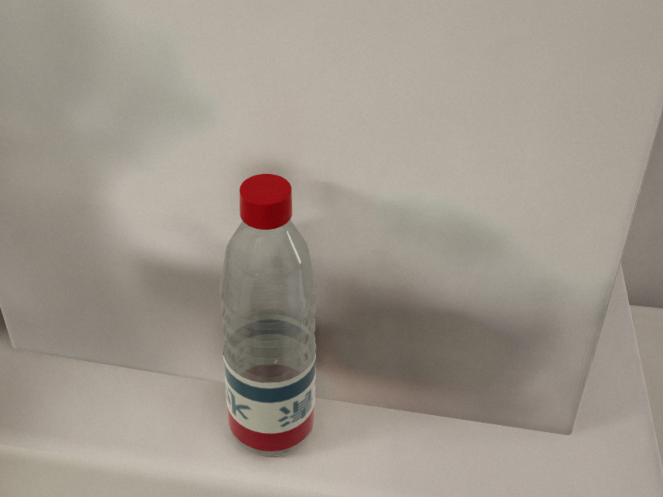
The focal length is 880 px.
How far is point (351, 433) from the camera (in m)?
0.650
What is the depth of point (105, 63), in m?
0.525
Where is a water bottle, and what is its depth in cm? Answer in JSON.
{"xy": [270, 264], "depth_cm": 52.5}
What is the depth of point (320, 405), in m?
0.671
